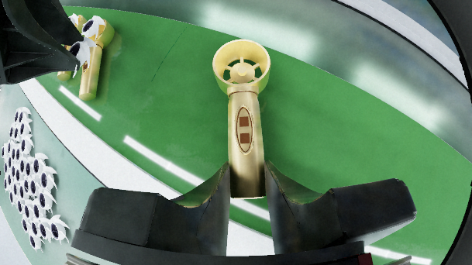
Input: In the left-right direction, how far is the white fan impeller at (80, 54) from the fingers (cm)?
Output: left by 15.7
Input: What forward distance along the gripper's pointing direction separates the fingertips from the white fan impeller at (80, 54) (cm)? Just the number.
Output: 6.1
